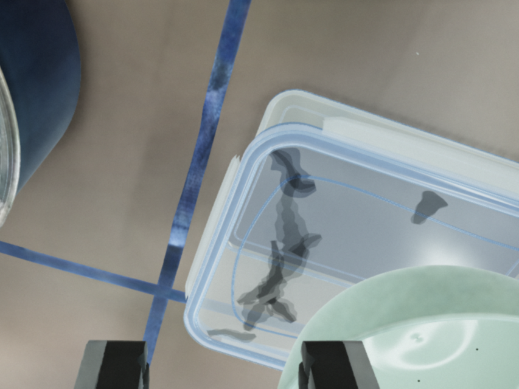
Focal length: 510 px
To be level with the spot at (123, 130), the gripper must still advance 17 cm.
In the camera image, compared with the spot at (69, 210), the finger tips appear lower.
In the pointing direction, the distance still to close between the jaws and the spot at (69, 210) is 18 cm.
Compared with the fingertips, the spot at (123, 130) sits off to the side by 5 cm left.
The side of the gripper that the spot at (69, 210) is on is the left.
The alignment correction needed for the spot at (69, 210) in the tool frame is 9 cm left and 6 cm down.
